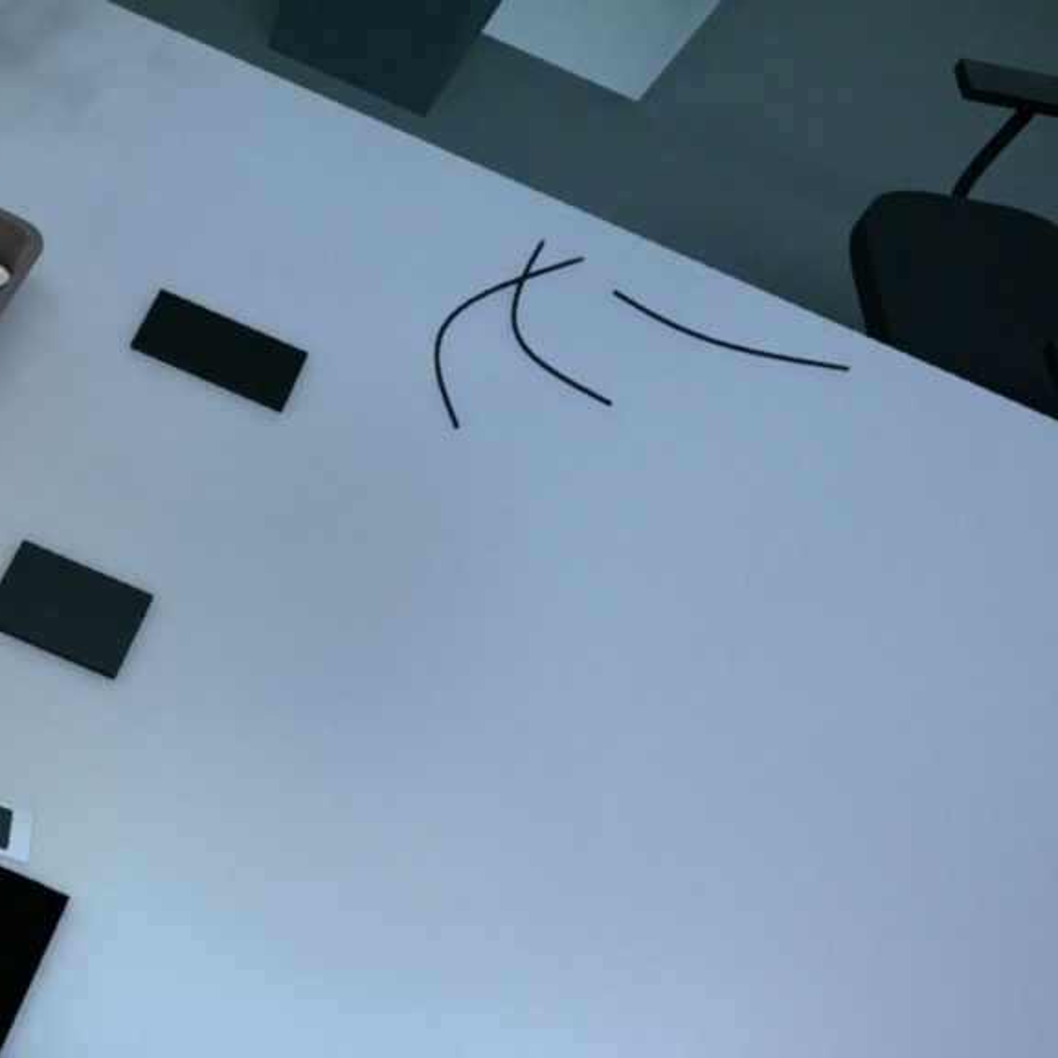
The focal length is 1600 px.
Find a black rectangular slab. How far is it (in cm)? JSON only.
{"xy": [210, 357], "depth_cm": 184.1}
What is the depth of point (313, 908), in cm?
154.1
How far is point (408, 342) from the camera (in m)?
1.938
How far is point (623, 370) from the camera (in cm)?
200.2
